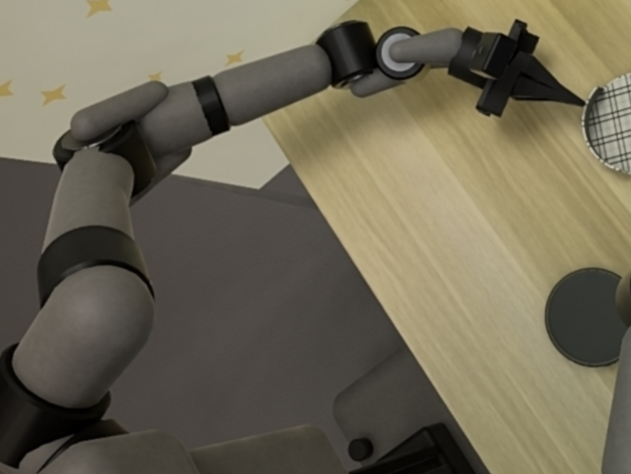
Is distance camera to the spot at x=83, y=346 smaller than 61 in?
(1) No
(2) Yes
(2) Yes

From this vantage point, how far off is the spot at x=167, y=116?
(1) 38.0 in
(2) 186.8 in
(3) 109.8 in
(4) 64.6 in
(1) 38.0 in

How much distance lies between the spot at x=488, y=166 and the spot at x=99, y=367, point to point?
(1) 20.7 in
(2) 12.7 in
(1) 20.7 in

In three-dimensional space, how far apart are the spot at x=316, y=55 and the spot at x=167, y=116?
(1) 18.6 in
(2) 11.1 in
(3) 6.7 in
(3) 6.7 in

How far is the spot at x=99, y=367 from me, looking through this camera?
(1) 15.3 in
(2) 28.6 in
(2) 28.6 in

